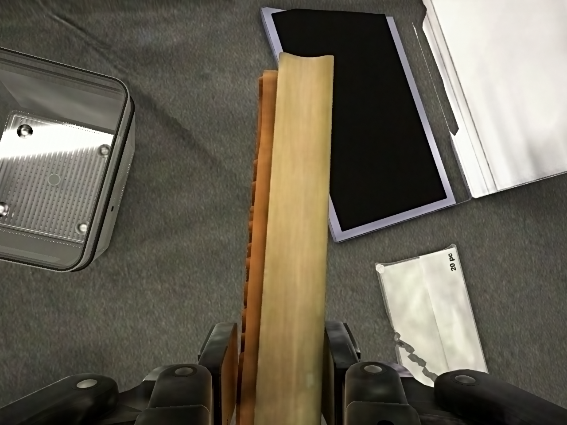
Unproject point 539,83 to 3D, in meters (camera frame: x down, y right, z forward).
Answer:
(-0.091, 0.179, 0.309)

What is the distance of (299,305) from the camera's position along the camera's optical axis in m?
0.125

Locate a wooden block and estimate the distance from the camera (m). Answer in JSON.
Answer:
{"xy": [265, 359], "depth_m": 0.119}

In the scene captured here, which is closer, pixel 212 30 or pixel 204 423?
pixel 204 423

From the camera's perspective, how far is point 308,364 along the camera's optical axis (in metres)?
0.120

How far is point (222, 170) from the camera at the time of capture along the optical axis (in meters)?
0.324

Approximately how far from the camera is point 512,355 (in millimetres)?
350

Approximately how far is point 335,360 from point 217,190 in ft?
0.760

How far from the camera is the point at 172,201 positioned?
0.320 metres

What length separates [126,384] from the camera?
30.1cm

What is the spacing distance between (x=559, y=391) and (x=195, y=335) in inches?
11.32

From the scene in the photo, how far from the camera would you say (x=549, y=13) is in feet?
0.971

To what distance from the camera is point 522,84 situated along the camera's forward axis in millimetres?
318

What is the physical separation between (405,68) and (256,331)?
0.293 m

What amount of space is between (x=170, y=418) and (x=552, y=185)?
393 millimetres

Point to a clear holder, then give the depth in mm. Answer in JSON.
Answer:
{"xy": [123, 151], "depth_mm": 243}

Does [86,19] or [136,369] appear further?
[86,19]

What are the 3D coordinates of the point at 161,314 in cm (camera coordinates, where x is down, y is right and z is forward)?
(7.2, -8.5, 31.0)

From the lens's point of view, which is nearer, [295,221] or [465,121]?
[295,221]
